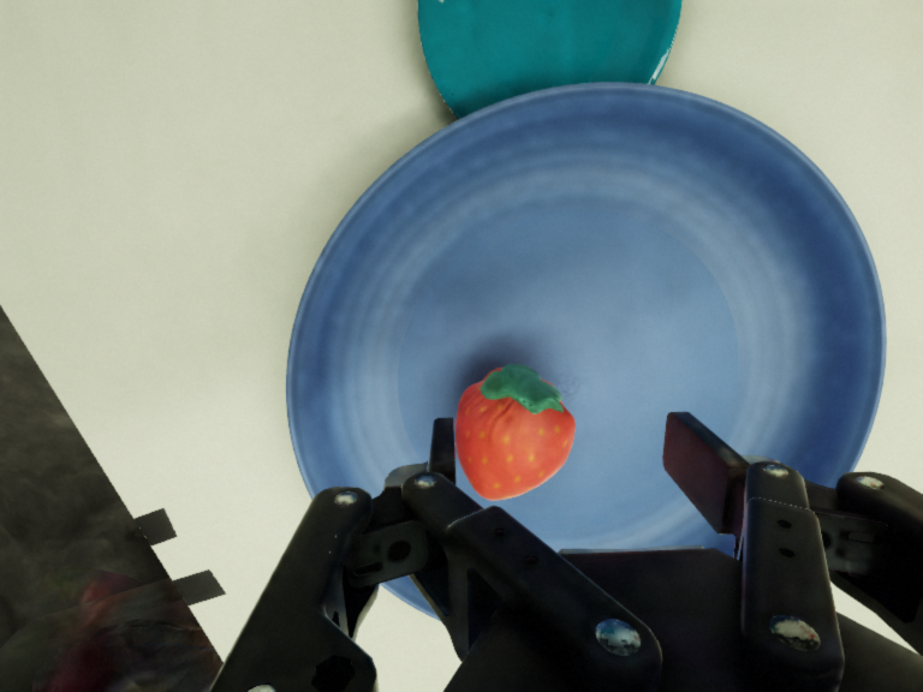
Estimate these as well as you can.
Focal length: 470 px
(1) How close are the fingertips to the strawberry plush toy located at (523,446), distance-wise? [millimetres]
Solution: 18
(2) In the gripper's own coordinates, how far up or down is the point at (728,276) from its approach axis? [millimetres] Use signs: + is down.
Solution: -46
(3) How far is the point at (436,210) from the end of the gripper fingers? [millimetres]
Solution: 103
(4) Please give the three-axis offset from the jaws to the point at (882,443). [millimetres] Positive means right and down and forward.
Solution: +190, +43, +66
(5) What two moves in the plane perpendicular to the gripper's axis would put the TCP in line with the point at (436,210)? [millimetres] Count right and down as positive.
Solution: -43, -75
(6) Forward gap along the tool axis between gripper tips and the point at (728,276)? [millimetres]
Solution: 60
